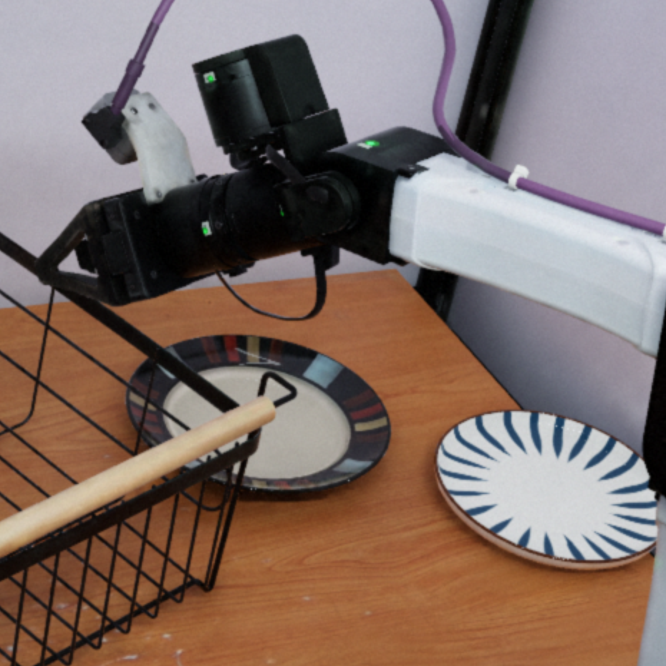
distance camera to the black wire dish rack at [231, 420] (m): 1.12
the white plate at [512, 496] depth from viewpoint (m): 1.44
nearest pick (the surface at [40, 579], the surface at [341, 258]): surface at [40, 579]
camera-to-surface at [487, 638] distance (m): 1.30
